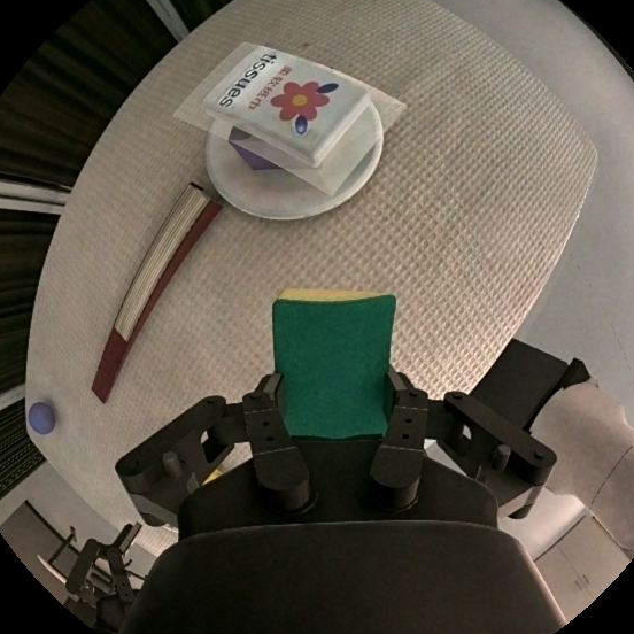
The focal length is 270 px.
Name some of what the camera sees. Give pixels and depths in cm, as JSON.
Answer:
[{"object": "folding fan", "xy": [137, 309], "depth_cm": 25.1}, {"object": "white packet", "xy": [265, 105], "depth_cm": 14.1}, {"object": "purple ball", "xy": [37, 412], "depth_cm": 27.1}]

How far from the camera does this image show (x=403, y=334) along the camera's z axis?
25.9 centimetres

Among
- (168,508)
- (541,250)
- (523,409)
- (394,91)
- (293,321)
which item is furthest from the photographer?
(523,409)

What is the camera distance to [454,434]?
0.097 m

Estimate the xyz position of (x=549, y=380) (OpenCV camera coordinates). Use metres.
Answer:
(0.322, 0.090, 0.270)

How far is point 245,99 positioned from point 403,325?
0.787 ft

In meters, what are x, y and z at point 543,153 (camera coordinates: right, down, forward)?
(0.282, -0.206, 0.208)

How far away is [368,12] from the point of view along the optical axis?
0.183 meters

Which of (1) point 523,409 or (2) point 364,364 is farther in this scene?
(1) point 523,409

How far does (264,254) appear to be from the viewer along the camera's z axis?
25.1cm

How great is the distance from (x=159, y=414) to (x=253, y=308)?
196 millimetres

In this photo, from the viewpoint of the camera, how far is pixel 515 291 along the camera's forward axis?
0.243 m

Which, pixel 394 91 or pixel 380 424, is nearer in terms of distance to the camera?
pixel 380 424

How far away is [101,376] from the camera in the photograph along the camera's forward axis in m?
0.281

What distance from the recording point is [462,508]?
4.6 cm

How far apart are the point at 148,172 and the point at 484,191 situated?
375 millimetres

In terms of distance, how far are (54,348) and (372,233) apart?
19.69 inches

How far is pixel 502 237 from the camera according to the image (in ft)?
0.768
